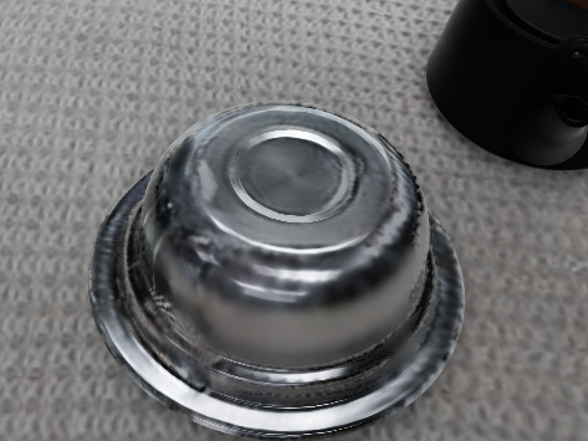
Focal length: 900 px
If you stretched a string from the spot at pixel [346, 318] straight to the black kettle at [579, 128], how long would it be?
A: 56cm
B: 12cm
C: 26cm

B

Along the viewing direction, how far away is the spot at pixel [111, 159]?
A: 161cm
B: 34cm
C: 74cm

B

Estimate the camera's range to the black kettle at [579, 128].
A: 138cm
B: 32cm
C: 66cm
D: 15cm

B

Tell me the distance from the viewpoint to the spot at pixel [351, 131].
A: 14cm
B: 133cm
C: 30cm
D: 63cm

C

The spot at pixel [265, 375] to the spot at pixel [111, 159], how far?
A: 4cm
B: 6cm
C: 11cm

C

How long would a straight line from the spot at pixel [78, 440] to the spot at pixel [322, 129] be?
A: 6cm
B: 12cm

B

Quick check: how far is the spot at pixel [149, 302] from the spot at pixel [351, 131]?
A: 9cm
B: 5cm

A

